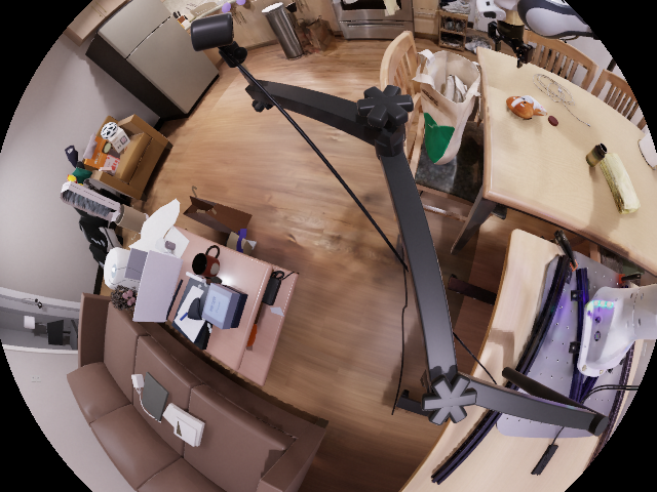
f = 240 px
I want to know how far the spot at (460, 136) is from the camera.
0.681 meters
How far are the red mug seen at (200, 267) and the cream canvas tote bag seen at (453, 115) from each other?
1.155 meters
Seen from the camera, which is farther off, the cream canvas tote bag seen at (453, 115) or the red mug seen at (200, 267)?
The red mug
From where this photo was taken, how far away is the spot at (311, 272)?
1.349 meters
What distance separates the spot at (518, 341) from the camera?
0.367 meters
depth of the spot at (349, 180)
1.427 meters
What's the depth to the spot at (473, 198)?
0.777 meters
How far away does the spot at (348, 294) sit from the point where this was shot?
1.262 meters
